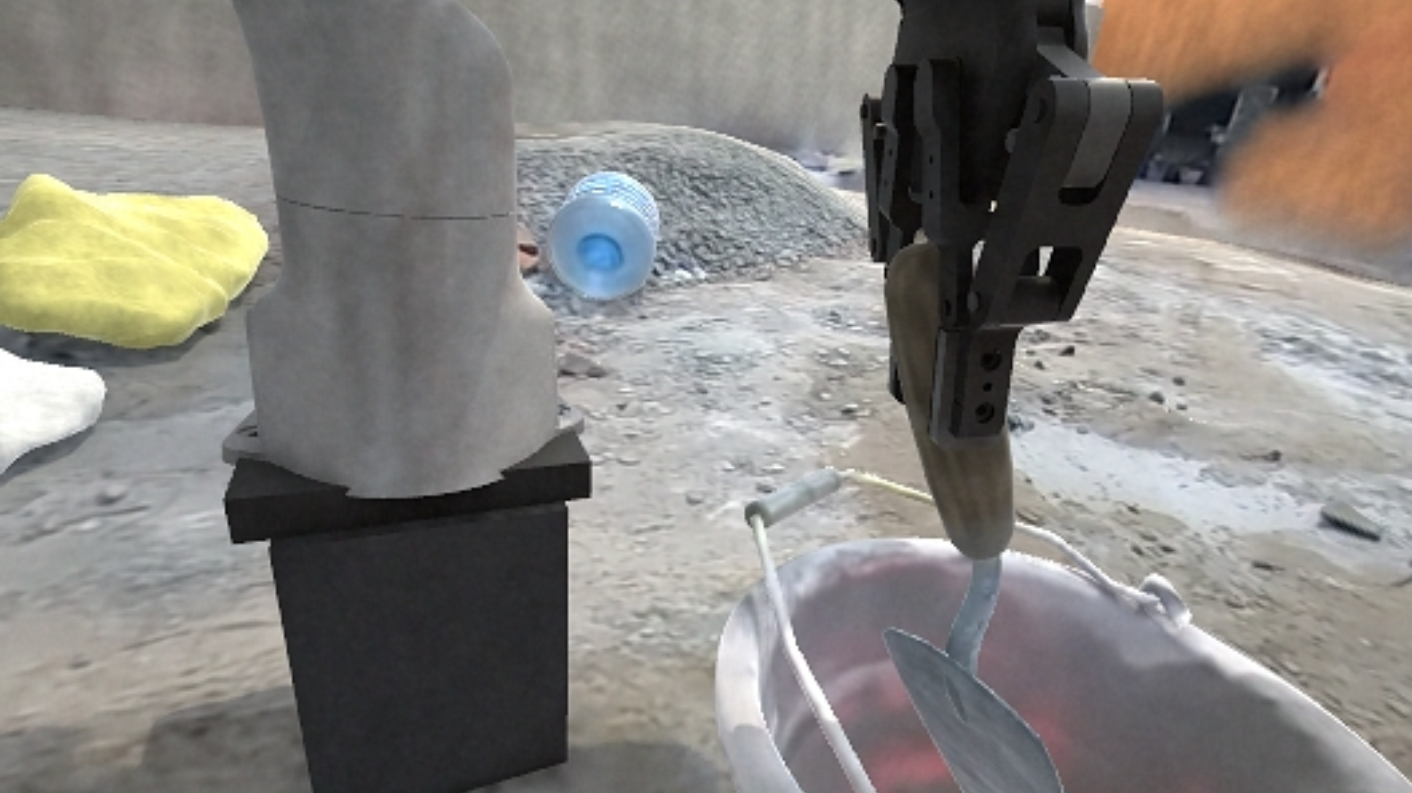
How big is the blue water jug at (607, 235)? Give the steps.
Actual size ≈ 26.8 cm
Opposite edges: (547, 235), (659, 235)
Size in pixels = 659 - 547 = 112 px
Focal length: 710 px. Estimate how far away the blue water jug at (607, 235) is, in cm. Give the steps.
Depth = focal length × actual size / size in pixels = 710 × 26.8 / 112 = 169.9 cm
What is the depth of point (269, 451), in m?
0.368
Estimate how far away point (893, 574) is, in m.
0.416
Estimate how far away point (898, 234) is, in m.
0.228
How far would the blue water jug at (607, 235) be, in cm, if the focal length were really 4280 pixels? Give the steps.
Depth = focal length × actual size / size in pixels = 4280 × 26.8 / 112 = 1024.1 cm
